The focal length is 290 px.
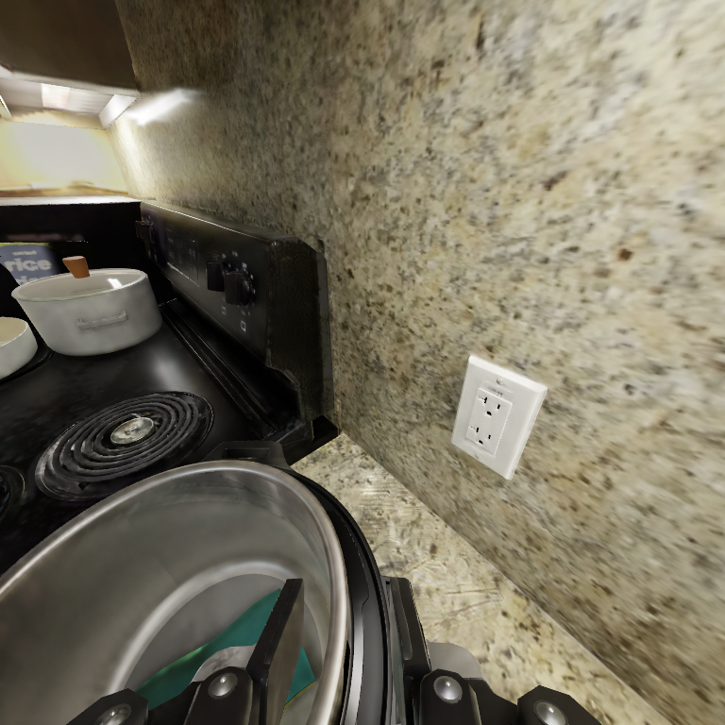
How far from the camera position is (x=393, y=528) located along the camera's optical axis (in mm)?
401

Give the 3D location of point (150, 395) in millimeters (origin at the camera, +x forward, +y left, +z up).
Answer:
(557, 401, -62)

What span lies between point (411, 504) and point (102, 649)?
33.9 cm

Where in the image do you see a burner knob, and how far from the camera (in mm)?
(234, 294), 385 mm

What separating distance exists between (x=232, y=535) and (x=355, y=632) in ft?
0.55

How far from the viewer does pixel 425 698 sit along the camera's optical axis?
61mm

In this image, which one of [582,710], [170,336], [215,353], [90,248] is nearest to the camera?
[582,710]

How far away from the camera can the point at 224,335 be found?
65.6cm

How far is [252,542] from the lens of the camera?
0.28m

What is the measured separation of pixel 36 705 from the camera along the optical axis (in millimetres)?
174

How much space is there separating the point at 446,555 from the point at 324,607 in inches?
7.16

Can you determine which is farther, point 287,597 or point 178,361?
point 178,361

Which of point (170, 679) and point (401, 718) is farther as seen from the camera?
point (170, 679)

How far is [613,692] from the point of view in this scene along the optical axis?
0.27m

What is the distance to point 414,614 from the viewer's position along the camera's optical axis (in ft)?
0.29

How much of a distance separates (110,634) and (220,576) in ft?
0.26

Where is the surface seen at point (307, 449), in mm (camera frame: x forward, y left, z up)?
(505, 95, -150)

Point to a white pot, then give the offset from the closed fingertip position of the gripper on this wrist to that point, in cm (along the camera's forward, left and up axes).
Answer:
[99, 318], offset (51.0, 54.5, 18.1)

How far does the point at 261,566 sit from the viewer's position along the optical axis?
0.29 metres
